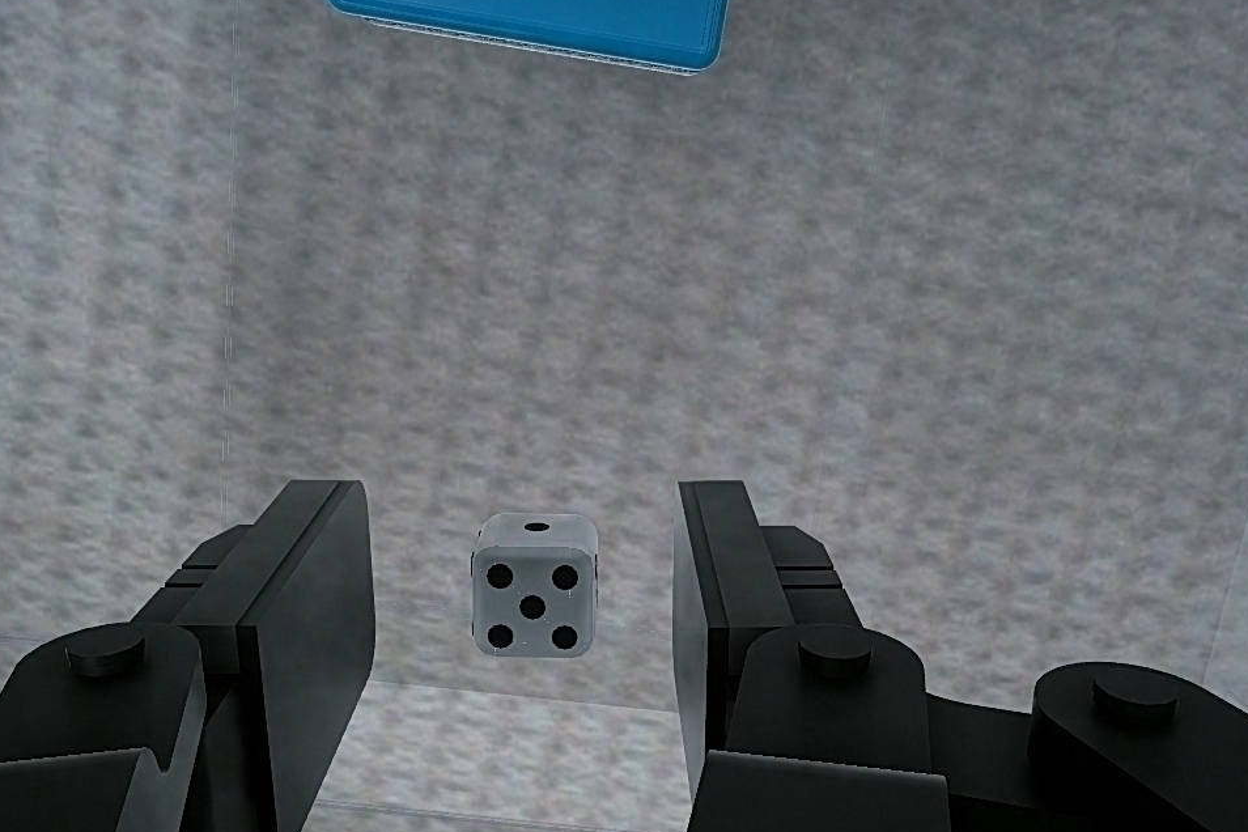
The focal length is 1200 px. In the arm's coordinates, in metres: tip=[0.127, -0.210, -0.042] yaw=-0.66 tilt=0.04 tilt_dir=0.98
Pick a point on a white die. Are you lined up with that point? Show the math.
White die: at (538, 615)
Going straight down, the gripper lands at: (540, 484)
Gap right in the picture ≈ 0.001 m
Gap up in the picture ≈ -0.012 m
Picture right, in the arm's axes = (cos(yaw), sin(yaw)) = (cos(-0.66), sin(-0.66)) = (0.790, -0.613)
Picture up, in the arm's axes = (-sin(yaw), cos(yaw)) = (0.613, 0.790)
Move = gap right × picture right + gap up × picture up = 0.001 × (0.790, -0.613) + (-0.012) × (0.613, 0.790) = (-0.007, -0.010) m
New position = tip + move = (0.127, -0.210) + (-0.007, -0.010) = (0.120, -0.220) m
Distance to move = √((-0.007)² + (-0.010)²) = 0.012 m
Lined up (within 0.02 m)? 0.012 < 0.02, so yes
